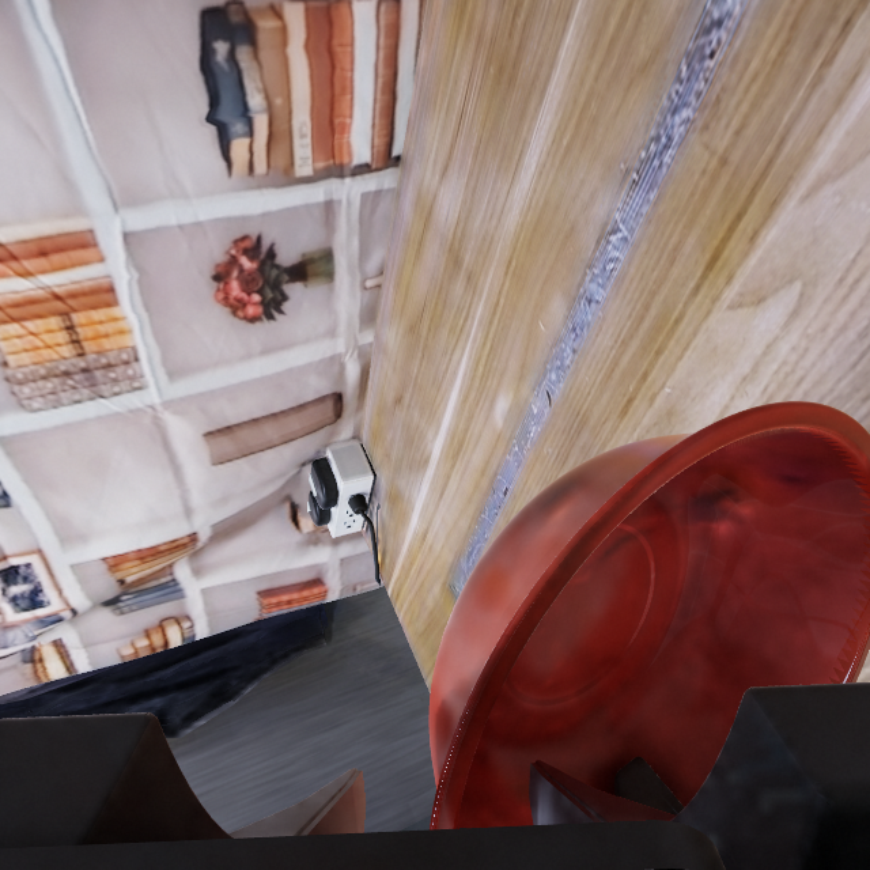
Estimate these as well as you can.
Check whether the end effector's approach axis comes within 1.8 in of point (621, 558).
No
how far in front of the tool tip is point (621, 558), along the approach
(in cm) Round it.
Around 7 cm
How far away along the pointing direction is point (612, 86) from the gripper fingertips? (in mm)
Around 283 mm
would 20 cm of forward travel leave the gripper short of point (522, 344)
Yes
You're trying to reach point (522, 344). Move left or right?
Right
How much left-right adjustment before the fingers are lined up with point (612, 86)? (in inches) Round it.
4 in to the right
